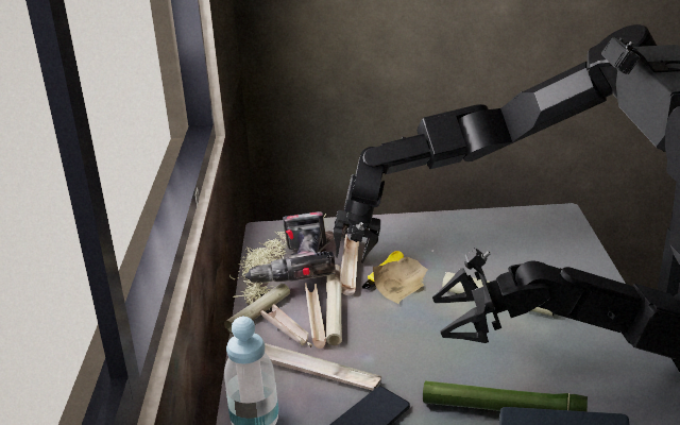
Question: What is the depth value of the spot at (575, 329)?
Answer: 1.64 m

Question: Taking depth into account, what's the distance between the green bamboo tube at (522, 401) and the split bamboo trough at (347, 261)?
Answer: 0.61 m

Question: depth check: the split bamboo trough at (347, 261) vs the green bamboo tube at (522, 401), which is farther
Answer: the split bamboo trough

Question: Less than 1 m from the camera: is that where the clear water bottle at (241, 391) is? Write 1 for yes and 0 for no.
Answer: 0

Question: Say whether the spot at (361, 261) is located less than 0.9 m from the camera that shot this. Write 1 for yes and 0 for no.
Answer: 0

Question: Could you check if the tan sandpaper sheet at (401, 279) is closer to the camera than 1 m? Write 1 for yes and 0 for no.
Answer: 0

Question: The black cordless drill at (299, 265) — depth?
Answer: 1.76 m

